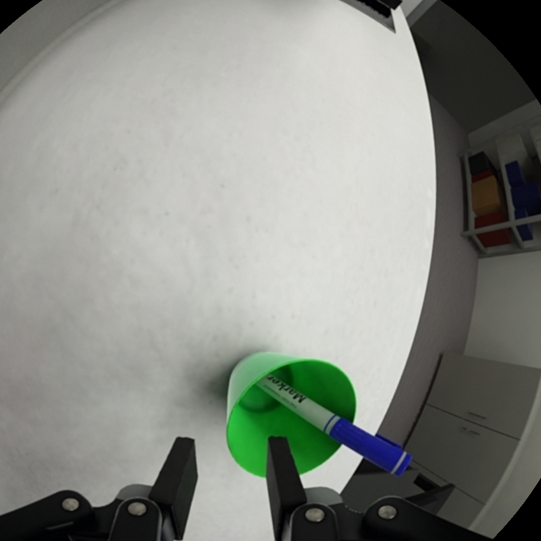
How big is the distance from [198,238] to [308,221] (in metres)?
0.096

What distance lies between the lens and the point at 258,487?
0.565ft

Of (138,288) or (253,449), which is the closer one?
(253,449)

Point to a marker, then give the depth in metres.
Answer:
(293, 399), 0.139 metres

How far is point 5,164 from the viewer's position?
126 mm

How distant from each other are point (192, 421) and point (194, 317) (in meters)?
0.089

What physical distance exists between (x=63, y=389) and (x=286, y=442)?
190mm

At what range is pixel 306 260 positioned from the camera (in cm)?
20.8

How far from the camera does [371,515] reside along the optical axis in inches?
1.35

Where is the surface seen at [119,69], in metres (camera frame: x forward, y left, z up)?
(0.173, 0.160, 0.239)

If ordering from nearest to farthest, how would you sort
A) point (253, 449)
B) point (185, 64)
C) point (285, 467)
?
1. point (285, 467)
2. point (253, 449)
3. point (185, 64)

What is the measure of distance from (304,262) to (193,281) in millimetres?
94

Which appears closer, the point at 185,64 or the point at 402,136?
the point at 185,64

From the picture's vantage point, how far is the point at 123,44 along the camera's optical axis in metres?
0.177

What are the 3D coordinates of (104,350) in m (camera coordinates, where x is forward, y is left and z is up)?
(0.150, 0.128, -0.061)

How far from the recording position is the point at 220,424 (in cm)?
17.1

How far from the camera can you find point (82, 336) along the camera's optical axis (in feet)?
0.476

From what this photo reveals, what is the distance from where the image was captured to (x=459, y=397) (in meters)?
1.109
